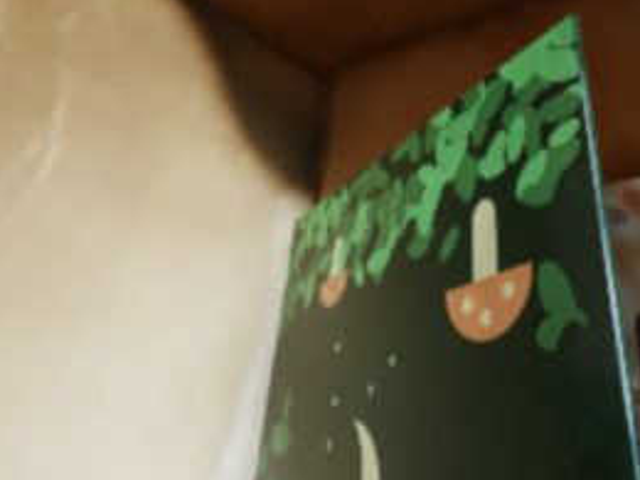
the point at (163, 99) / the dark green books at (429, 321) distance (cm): 19
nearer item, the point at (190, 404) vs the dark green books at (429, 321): dark green books at (429, 321)
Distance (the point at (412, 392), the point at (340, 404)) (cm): 5
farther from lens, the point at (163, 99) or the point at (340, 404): point at (163, 99)
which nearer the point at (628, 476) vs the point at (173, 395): point at (628, 476)
